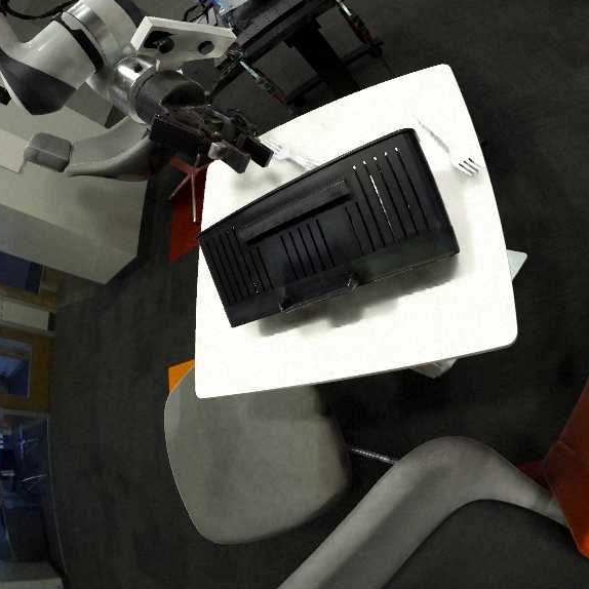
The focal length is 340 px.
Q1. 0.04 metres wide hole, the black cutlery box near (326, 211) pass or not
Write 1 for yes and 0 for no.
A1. 0

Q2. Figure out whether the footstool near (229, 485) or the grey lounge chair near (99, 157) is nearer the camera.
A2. the footstool

